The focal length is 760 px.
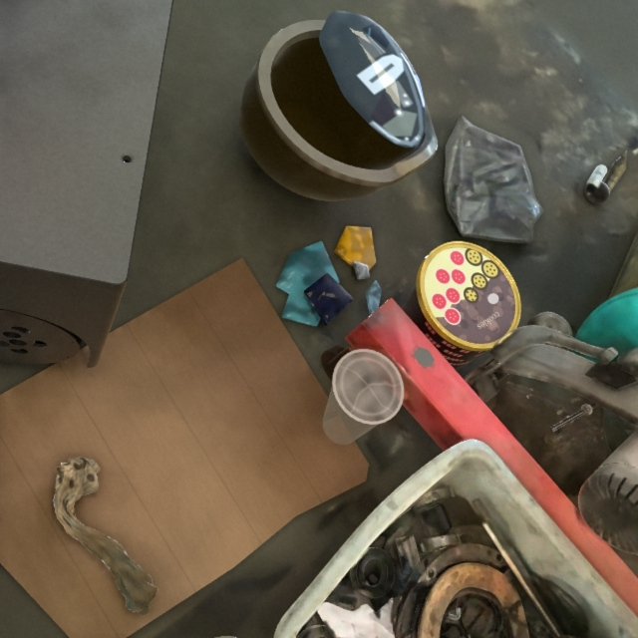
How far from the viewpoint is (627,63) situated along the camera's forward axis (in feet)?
5.578

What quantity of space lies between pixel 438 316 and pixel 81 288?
0.506 m

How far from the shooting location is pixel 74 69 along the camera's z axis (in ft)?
2.668

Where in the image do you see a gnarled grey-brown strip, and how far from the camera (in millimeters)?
(122, 567), 904 millimeters

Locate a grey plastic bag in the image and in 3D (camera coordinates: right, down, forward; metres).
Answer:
(474, 163), at (0.281, -0.281, 1.383)

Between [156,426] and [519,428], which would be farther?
[519,428]

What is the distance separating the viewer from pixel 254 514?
103.0 centimetres

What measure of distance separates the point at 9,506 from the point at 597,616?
0.763 metres

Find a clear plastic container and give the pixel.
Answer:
(364, 377)

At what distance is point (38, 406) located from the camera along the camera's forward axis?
980mm

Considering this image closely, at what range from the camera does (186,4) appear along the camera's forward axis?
1310 millimetres

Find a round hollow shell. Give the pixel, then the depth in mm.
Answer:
(357,88), 1065 mm

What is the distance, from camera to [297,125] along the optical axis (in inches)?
48.71

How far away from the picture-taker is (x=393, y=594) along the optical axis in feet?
3.293

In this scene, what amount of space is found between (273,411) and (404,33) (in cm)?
81.8

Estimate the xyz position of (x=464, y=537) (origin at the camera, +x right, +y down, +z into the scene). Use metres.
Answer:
(0.198, 0.299, 1.044)

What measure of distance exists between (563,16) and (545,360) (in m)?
0.976

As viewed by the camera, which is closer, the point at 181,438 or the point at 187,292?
the point at 181,438

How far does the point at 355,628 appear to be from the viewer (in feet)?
3.056

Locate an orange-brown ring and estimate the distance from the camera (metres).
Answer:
(435, 605), 0.964 metres

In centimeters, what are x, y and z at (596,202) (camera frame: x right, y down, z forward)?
(53.8, -22.5, 148.1)

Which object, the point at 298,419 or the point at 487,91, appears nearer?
the point at 298,419
